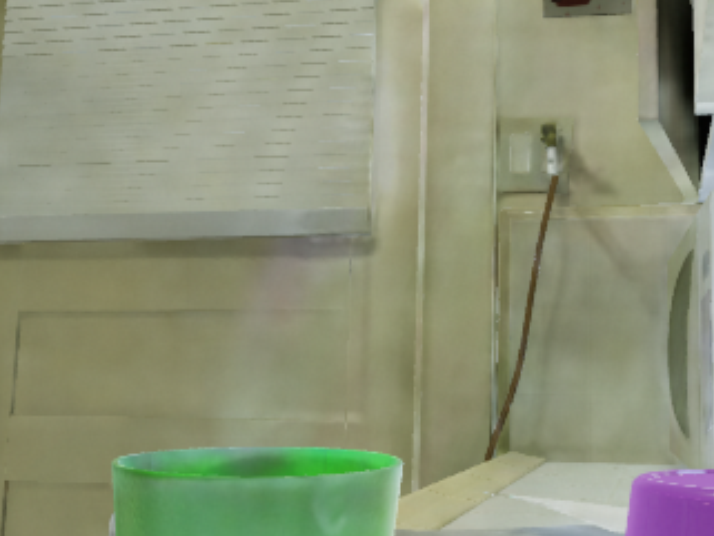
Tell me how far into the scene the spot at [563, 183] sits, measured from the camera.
About 1.26m.

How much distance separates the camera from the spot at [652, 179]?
About 1.22m.

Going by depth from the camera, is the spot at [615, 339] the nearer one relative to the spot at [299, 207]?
Yes.

